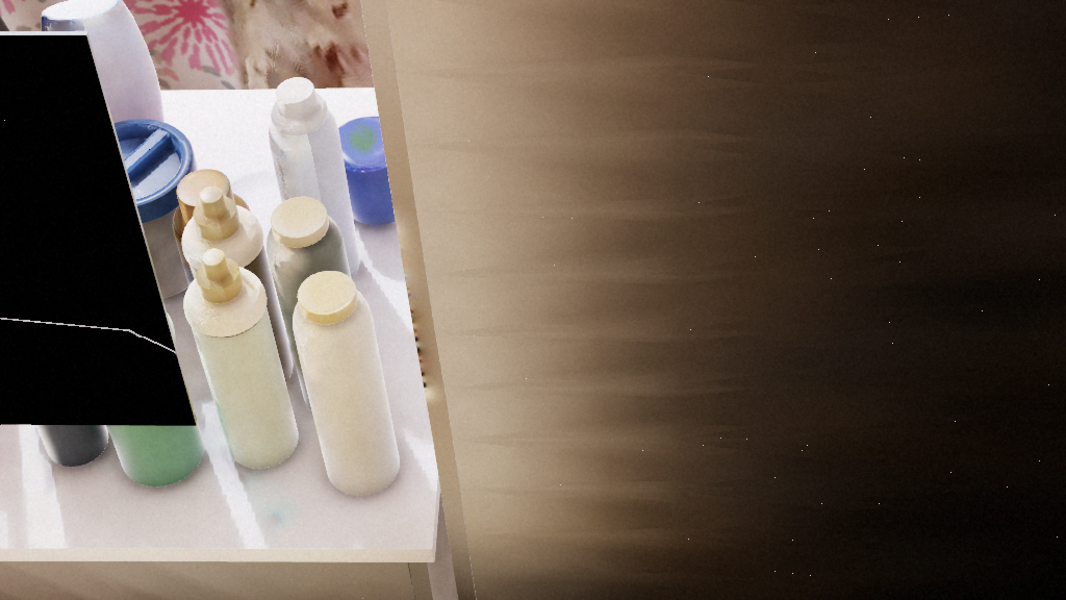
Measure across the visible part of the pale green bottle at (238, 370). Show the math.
True size ≈ 4.6 cm
Opposite edges: (207, 379), (279, 360)
Size in pixels = √((279 - 207)² + (379 - 360)²) = 74 px
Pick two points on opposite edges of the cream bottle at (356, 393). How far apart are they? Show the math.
True size ≈ 4.7 cm
Opposite edges: (310, 402), (386, 388)
Size in pixels = √((386 - 310)² + (402 - 388)²) = 77 px
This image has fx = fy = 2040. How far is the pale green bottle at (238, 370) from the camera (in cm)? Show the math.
Depth = focal length · true size / size in pixels = 2040 · 4.6 / 74 = 126.8 cm
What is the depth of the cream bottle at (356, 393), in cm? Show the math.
Depth = focal length · true size / size in pixels = 2040 · 4.7 / 77 = 124.5 cm
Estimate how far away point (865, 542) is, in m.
1.272
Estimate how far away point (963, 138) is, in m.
1.009
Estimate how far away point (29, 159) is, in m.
0.987
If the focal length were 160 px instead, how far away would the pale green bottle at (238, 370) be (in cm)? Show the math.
Depth = focal length · true size / size in pixels = 160 · 4.6 / 74 = 9.9 cm
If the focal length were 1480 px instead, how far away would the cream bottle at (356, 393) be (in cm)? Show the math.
Depth = focal length · true size / size in pixels = 1480 · 4.7 / 77 = 90.3 cm
